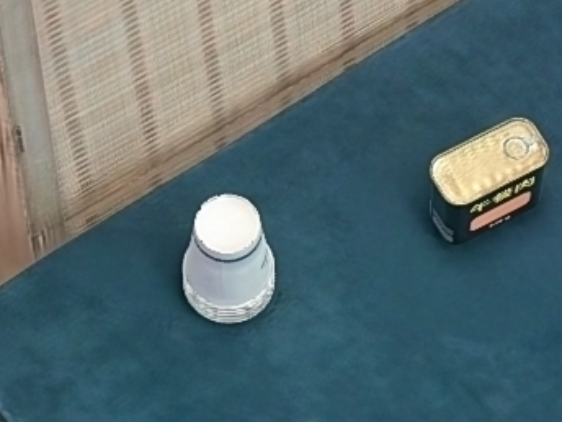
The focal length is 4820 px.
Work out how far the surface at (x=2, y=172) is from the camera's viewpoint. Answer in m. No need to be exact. 3.9
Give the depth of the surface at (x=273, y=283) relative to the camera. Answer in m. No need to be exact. 3.9
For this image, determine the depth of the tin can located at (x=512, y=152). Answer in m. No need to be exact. 3.9
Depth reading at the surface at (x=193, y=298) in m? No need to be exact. 3.9
